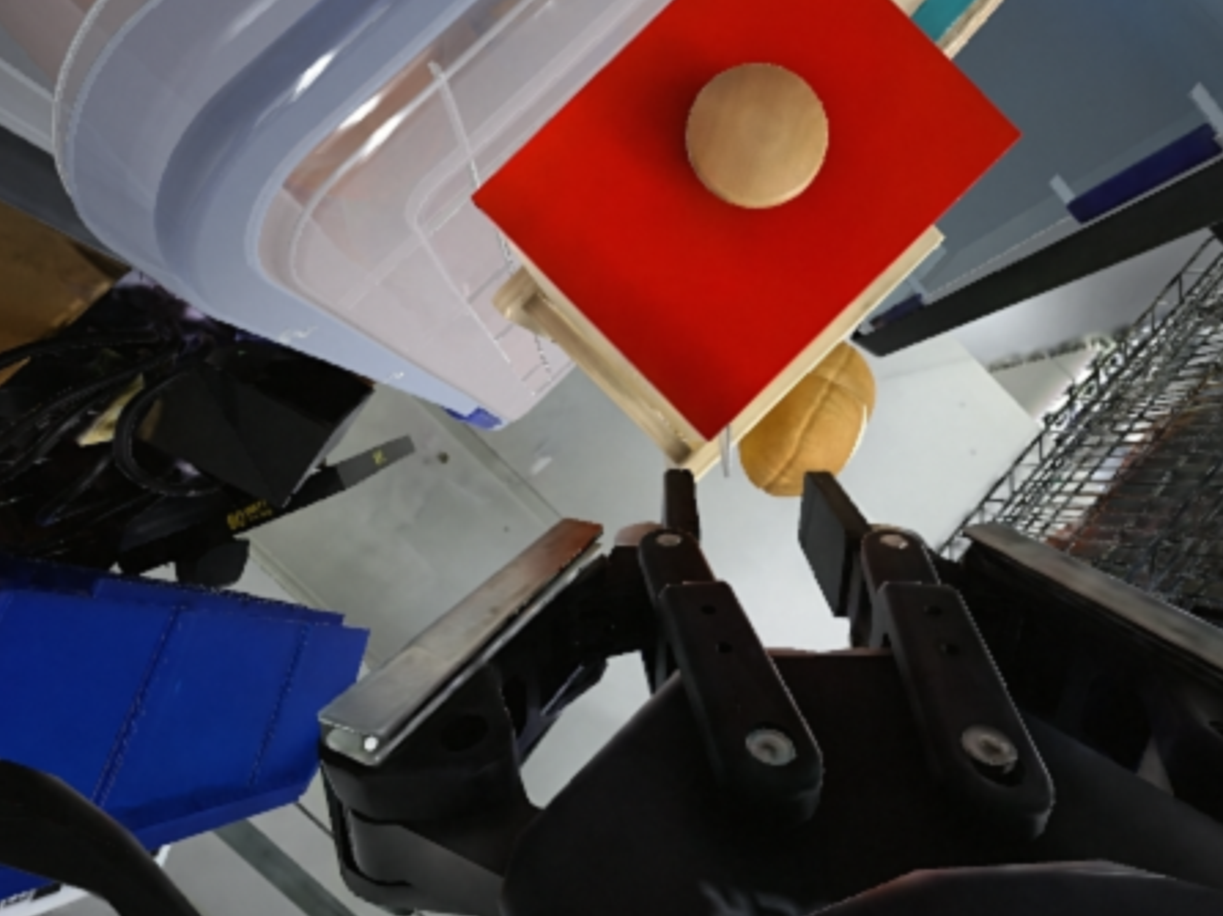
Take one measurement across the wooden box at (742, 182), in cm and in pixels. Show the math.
Actual span ≈ 15.7 cm
Endpoints: (567, 354), (910, 19)
Span in the image = √((910 − 567)² + (354 − 19)²) = 479 px
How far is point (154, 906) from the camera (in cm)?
5.3
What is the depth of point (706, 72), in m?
0.161
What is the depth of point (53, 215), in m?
0.167
